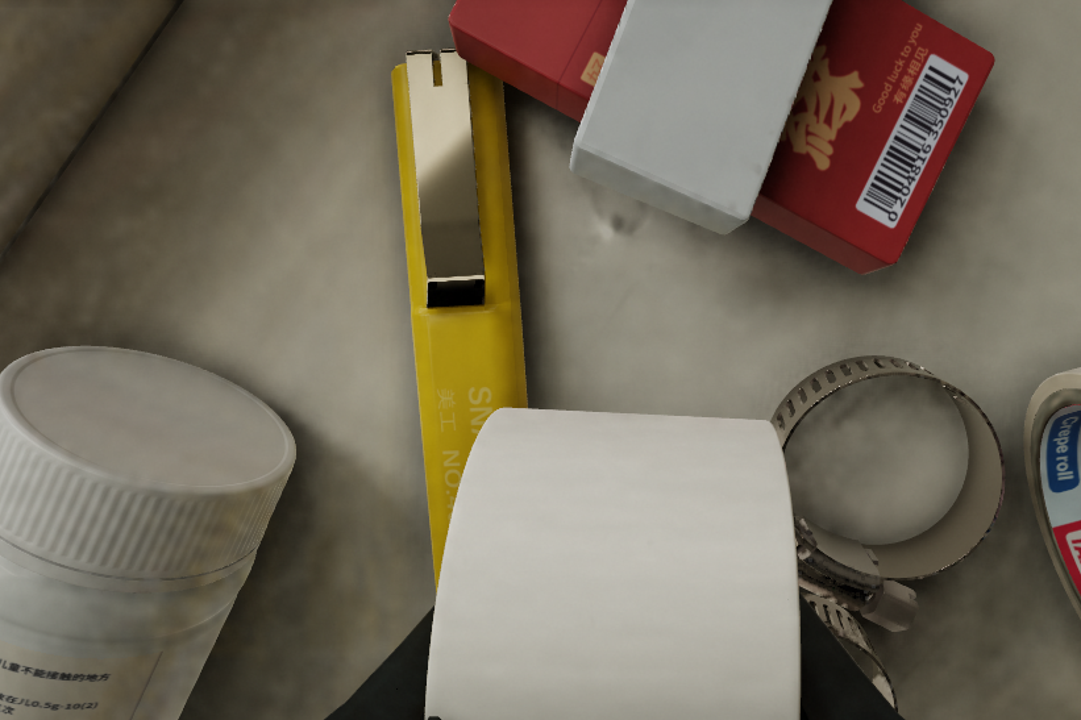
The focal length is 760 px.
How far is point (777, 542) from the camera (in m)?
0.065
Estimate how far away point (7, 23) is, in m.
0.099
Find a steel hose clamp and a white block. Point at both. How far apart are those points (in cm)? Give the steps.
Steel hose clamp: pixel (867, 582), depth ≈ 12.2 cm
White block: pixel (693, 109), depth ≈ 9.2 cm
Difference across the image ≈ 7.2 cm
Depth difference = 12.2 - 9.2 = 3.0 cm
Straight-line distance = sqrt(difference across the image^2 + depth difference^2) = sqrt(7.2^2 + 3.0^2) = 7.8 cm
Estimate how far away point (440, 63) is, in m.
0.112
